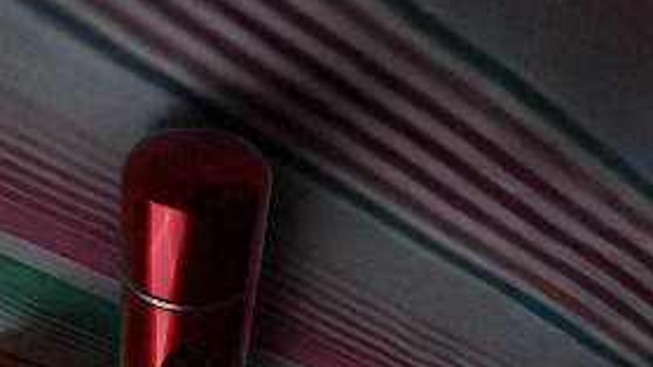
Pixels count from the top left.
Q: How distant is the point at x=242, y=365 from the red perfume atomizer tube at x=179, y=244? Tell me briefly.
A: Close to 0.035 m.
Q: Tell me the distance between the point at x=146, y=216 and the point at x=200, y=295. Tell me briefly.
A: Best guess: 0.016 m.
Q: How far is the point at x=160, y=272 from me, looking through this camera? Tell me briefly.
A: About 0.103 m from the camera.
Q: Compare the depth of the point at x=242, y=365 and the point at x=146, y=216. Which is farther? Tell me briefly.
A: The point at x=242, y=365, by depth.
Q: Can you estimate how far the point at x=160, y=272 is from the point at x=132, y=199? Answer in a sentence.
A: I'd say 0.012 m.
